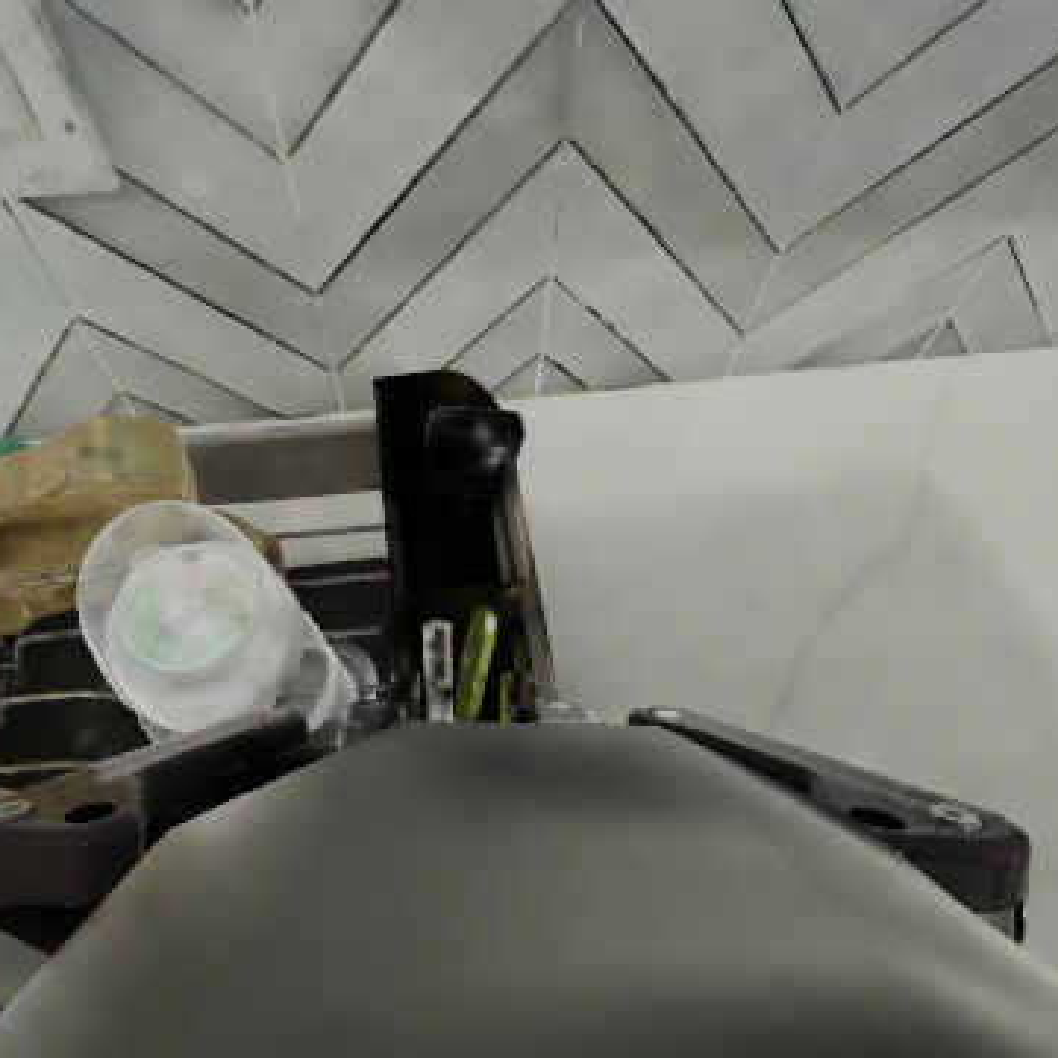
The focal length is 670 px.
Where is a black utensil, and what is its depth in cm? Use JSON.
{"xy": [477, 448], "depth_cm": 28.2}
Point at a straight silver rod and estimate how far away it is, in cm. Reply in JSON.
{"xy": [436, 630], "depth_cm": 17.9}
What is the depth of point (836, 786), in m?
0.092
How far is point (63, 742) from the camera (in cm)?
37.4
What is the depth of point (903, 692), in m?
0.381
